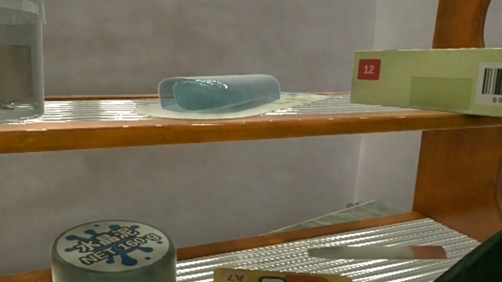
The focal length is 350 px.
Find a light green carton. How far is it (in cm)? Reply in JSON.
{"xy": [451, 75], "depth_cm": 18.9}
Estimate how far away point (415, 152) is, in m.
0.462
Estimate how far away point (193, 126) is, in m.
0.141
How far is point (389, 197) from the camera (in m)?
0.493
